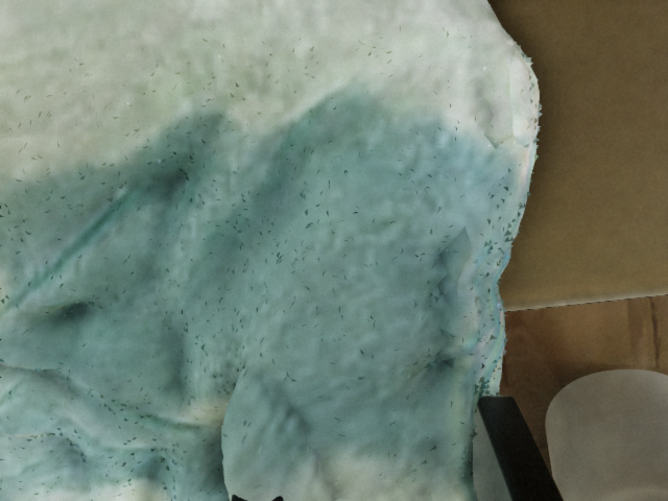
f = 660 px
Query: Is point (x=156, y=367) nearer the camera than point (x=255, y=473) is? Write 1 for yes and 0 for no.
Result: 0
Query: So how far away from us is point (x=251, y=343) in this picture? Use centimeters. Round it. Don't use digits.
Result: Ten centimetres
Query: Tell me the distance from the camera to point (x=363, y=445). Use centimeters. Round it. Don't use digits.
Result: Ten centimetres
Query: does point (x=47, y=132) sit further than 20 centimetres away from the lens
Write 1 for yes and 0 for no.
Result: 0
Query: Point (x=340, y=62) is how far from the camera? Use centimeters. Round it. Don't use digits.
Result: Ten centimetres
Query: How far is point (x=201, y=207) from where the picture was taken? Use centimeters. Round it. Don't use digits.
Result: Eleven centimetres
Query: How far off is point (x=47, y=132) from point (x=156, y=367)? Use centimeters. Round it. Don't use digits.
Result: Four centimetres
